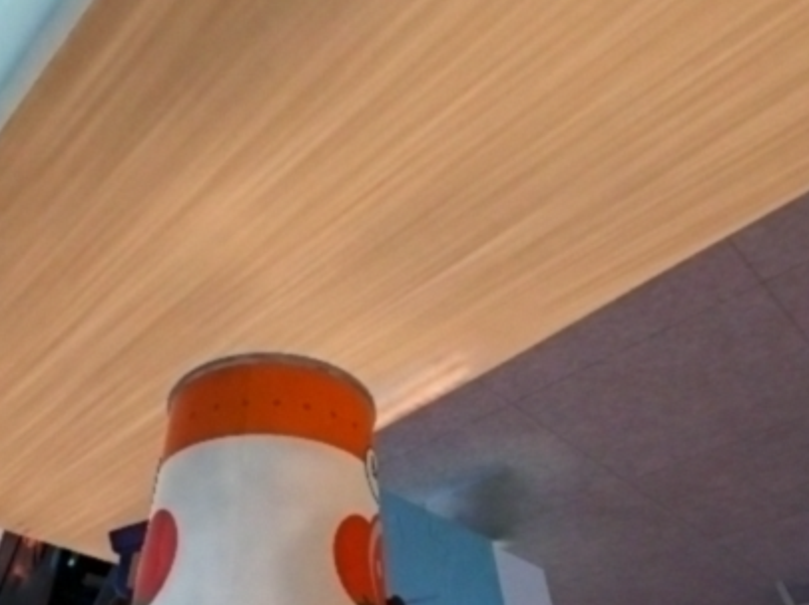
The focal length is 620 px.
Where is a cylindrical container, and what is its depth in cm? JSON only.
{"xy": [279, 560], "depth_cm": 9.6}
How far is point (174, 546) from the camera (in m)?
0.101
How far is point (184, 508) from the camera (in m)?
0.105
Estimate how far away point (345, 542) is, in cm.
10.3
